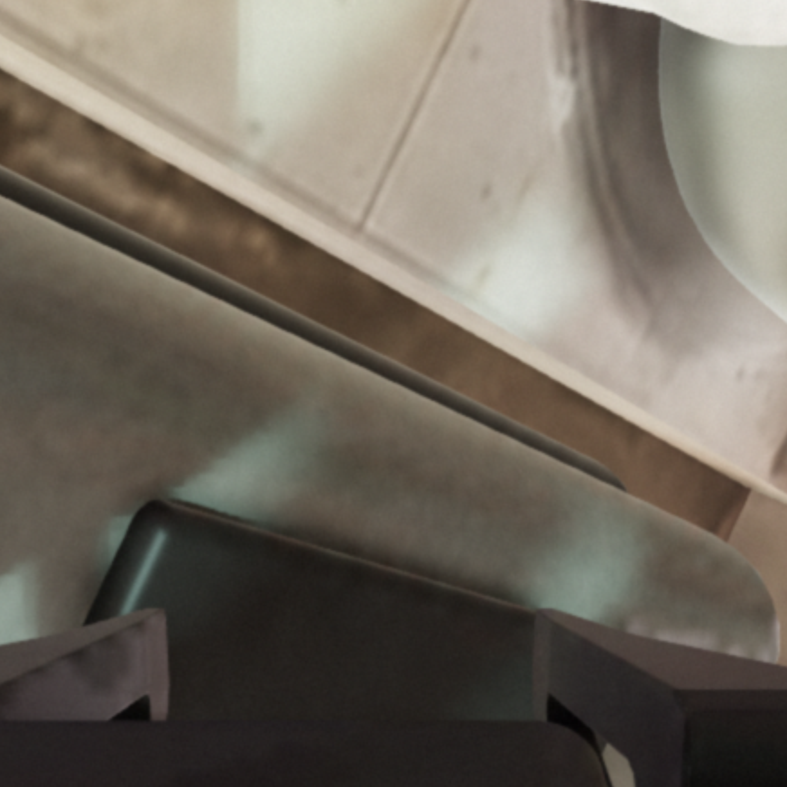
gripper tip distance to pixel <35, 529>	0.068 m.
sideways offset of pixel <482, 459> from fingertips	Right by 0.031 m.
finger-to-pixel <347, 627> gap	0.096 m.
gripper approach distance pixel <482, 459>	0.148 m.
